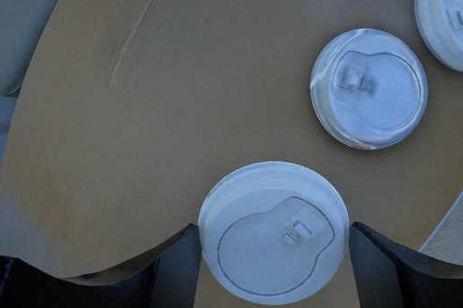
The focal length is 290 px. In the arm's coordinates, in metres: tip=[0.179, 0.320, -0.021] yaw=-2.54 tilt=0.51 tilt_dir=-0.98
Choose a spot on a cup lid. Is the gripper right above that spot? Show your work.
Cup lid: pixel (456, 1)
Spot straight below the gripper: (271, 183)
Offset right in the image ~ 0.123 m
Offset up in the image ~ 0.129 m
Image right, in the arm's axes = (cos(yaw), sin(yaw)) = (cos(-2.54), sin(-2.54)) = (-0.824, -0.566)
Image up, in the arm's axes = (-sin(yaw), cos(yaw)) = (0.566, -0.824)
Move = offset right * image right + offset up * image up = 0.123 * (-0.824, -0.566) + 0.129 * (0.566, -0.824) = (-0.028, -0.176) m
Target = tip + move = (0.179, 0.320) + (-0.028, -0.176) = (0.151, 0.144) m
Length of the move = sqrt((-0.028)**2 + (-0.176)**2) = 0.178 m
Lined up (within 0.02 m)? 0.178 >= 0.02, so no
